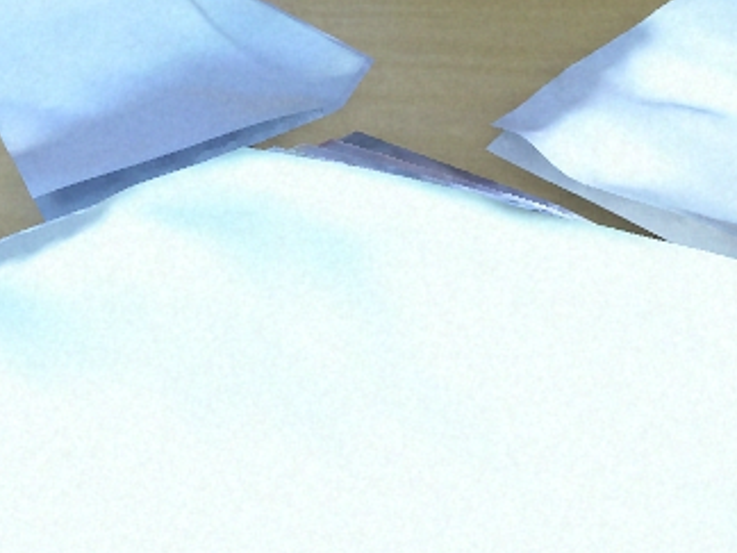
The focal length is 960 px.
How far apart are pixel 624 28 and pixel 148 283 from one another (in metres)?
0.16

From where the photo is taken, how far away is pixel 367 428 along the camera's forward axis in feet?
0.45

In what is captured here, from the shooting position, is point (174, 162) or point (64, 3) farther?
point (64, 3)

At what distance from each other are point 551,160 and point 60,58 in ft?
0.53

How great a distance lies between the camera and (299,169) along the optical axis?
189 millimetres

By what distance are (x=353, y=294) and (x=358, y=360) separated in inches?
0.57

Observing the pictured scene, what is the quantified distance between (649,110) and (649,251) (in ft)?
0.25

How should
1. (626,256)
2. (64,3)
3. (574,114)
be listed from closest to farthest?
1. (626,256)
2. (574,114)
3. (64,3)

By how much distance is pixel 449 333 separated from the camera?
0.15 m

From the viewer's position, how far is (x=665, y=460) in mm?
123

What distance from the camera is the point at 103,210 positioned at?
19.0 cm

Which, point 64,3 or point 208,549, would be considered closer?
point 208,549

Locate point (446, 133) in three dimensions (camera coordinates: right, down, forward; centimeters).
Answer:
(1.9, -3.5, 22.9)

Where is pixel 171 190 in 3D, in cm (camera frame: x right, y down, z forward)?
(-3.9, -1.7, 19.1)

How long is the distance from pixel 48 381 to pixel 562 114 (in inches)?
4.90

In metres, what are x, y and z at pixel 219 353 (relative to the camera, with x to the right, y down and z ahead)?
(-0.024, 0.012, 0.153)

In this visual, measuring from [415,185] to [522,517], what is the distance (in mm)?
73

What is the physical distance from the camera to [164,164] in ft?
0.75

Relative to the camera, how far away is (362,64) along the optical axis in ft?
0.86

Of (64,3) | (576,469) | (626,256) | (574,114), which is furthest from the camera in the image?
(64,3)

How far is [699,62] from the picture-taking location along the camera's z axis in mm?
230

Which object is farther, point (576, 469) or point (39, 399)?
point (39, 399)

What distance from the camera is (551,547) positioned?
4.63 inches
